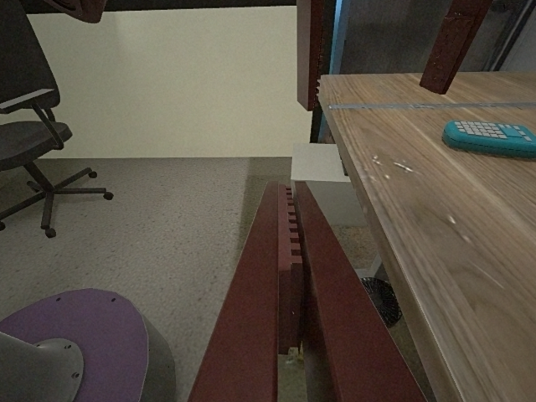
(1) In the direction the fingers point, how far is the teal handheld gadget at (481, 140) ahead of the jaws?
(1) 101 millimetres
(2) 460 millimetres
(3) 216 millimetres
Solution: 3
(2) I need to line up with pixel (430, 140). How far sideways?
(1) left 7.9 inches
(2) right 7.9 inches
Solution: 2
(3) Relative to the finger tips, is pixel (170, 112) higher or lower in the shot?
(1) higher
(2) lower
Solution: 1
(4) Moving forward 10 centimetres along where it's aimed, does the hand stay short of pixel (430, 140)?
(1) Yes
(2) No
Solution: 1
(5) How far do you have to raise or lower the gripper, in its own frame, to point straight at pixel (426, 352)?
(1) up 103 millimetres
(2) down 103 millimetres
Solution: 2
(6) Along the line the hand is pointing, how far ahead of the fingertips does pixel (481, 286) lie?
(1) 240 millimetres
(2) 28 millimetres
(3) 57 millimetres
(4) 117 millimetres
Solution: 3
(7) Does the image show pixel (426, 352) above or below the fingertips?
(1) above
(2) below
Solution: 2
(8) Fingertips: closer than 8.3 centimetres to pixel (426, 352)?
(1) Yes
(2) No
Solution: 2
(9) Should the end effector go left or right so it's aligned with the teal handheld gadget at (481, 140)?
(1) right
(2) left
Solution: 1
